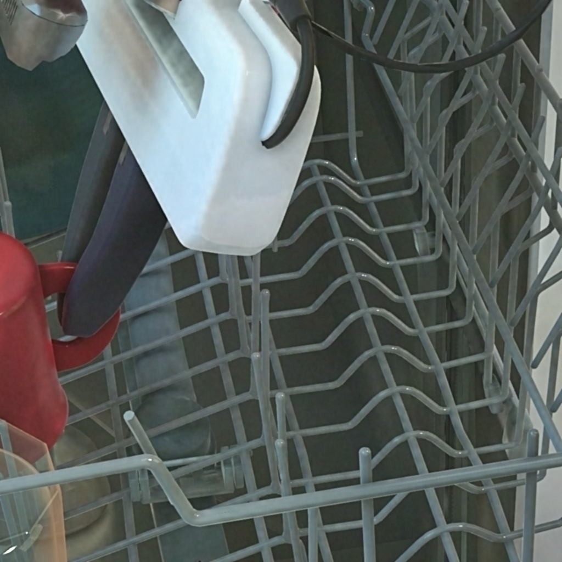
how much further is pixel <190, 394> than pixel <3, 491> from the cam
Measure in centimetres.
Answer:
26.3
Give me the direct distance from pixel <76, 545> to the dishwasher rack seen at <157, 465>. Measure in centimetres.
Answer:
80.5
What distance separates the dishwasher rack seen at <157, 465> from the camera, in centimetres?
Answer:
50.7
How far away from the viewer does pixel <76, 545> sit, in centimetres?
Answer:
128.7
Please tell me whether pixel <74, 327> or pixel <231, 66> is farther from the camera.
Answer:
pixel <74, 327>
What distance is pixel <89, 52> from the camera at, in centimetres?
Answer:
65.8
